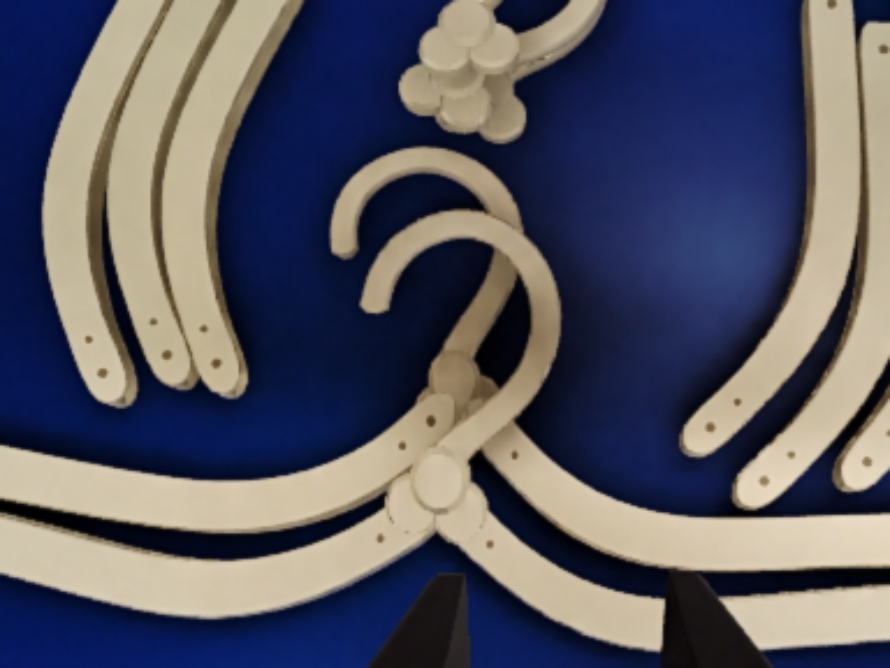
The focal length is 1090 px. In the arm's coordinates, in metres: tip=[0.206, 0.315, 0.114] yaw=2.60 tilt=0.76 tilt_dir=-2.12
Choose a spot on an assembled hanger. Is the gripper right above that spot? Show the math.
Assembled hanger: pixel (441, 490)
Spot straight below the gripper: (557, 598)
Error right in the image ≈ -0.025 m
Error up in the image ≈ 0.024 m
Image right, in the arm's axes = (cos(yaw), sin(yaw)) = (cos(2.60), sin(2.60)) = (-0.857, 0.516)
Image up, in the arm's axes = (-sin(yaw), cos(yaw)) = (-0.516, -0.857)
Move = error right · image right + error up · image up = -0.025 · (-0.857, 0.516) + 0.024 · (-0.516, -0.857) = (0.009, -0.033) m
Goal = tip + move = (0.206, 0.315) + (0.009, -0.033) = (0.215, 0.282) m
Distance to move = √(0.009² + (-0.033)²) = 0.034 m
Lined up (within 0.02 m)? 0.034 ≥ 0.02, so no
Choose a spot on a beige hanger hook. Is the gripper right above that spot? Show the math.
Beige hanger hook: pixel (455, 31)
Spot straight below the gripper: (557, 598)
Error right in the image ≈ -0.023 m
Error up in the image ≈ 0.131 m
Image right, in the arm's axes = (cos(yaw), sin(yaw)) = (cos(2.60), sin(2.60)) = (-0.857, 0.516)
Image up, in the arm's axes = (-sin(yaw), cos(yaw)) = (-0.516, -0.857)
Move = error right · image right + error up · image up = -0.023 · (-0.857, 0.516) + 0.131 · (-0.516, -0.857) = (-0.048, -0.124) m
Goal = tip + move = (0.206, 0.315) + (-0.048, -0.124) = (0.158, 0.191) m
Distance to move = √((-0.048)² + (-0.124)²) = 0.133 m
Lined up (within 0.02 m)? 0.133 ≥ 0.02, so no
